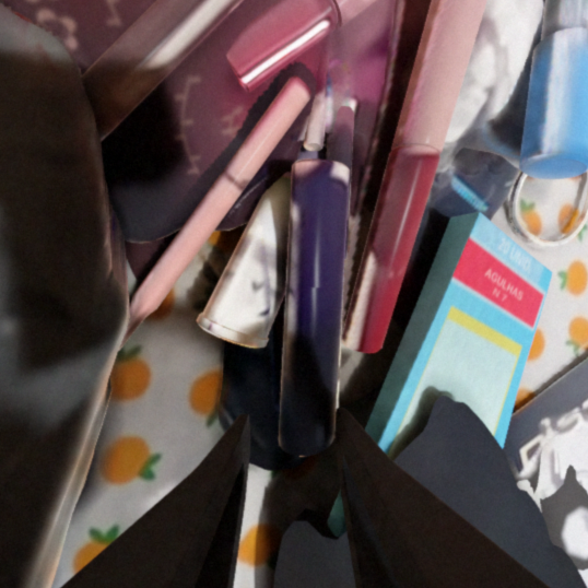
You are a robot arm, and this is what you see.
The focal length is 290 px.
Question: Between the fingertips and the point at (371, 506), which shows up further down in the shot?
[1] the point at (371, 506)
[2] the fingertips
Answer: 1

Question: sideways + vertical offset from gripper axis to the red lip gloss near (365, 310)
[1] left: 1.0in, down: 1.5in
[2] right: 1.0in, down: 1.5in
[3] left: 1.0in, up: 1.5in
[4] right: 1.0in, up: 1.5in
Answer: 4

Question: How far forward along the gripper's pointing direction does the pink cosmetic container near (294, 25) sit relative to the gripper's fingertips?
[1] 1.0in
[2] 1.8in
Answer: 1

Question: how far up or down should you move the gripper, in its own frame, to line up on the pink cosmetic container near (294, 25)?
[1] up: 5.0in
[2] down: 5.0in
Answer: 1

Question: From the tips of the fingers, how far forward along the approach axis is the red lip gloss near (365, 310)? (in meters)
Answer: 0.014m

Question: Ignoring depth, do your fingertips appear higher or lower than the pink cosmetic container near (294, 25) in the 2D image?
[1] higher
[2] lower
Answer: 2

